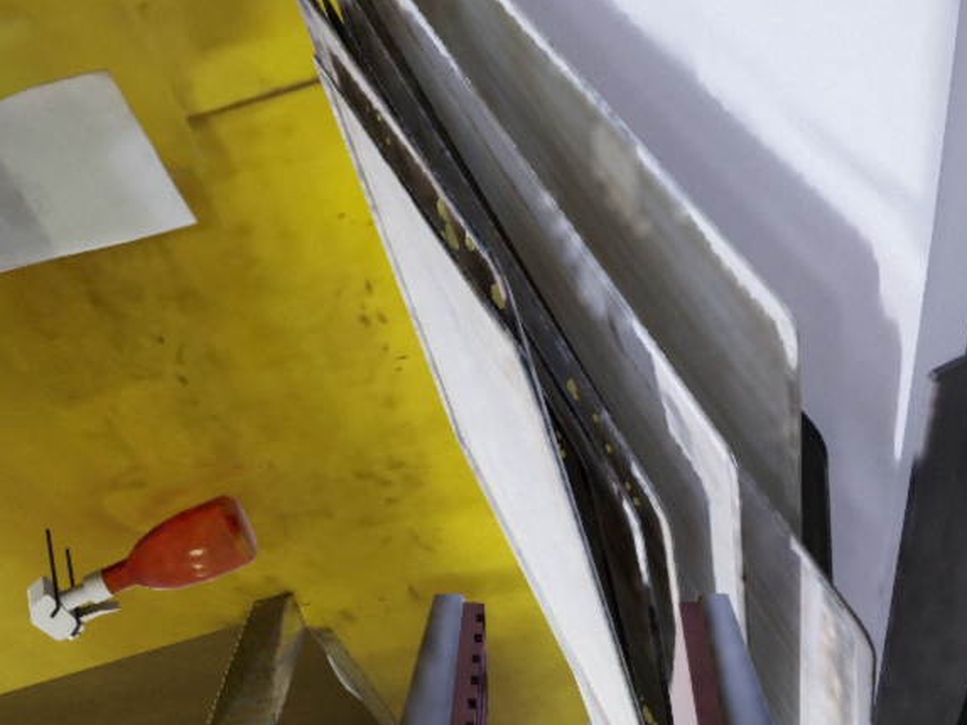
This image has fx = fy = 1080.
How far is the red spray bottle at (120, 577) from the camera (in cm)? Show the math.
True size ≈ 21.7 cm
Edges: (30, 616), (249, 523)
Size in the image = √((249 − 30)² + (616 − 523)²) = 238 px
Distance from the camera = focal length × true size ÷ size in the image = 1080 × 21.7 ÷ 238 = 98.5 cm
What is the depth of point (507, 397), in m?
0.427
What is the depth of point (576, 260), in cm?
37.3
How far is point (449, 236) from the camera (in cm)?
43.0
